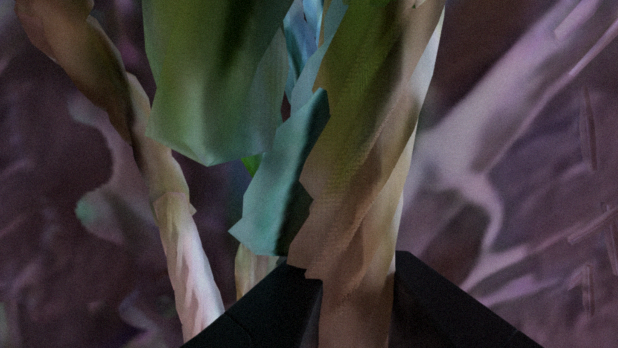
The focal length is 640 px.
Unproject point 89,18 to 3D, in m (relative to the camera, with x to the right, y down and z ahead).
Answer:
(-0.080, -0.057, 0.233)

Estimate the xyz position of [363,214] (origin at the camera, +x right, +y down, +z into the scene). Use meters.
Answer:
(0.007, 0.006, 0.088)

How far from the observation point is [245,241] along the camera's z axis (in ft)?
0.32

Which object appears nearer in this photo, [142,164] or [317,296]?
[317,296]

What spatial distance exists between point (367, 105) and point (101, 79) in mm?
174

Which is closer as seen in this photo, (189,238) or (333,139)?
(333,139)

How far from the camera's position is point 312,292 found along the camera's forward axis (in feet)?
0.29

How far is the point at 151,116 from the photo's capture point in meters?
0.09

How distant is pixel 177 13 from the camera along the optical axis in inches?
3.42

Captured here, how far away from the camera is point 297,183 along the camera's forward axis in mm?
93

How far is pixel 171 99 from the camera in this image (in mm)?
90

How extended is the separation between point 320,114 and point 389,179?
0.044 ft

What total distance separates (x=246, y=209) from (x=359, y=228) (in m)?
0.02

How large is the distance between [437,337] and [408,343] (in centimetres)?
1.3

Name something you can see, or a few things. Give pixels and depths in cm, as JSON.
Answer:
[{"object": "onion", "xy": [212, 112], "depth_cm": 8.9}]

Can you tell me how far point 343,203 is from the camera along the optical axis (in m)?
0.09

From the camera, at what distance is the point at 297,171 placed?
0.303ft
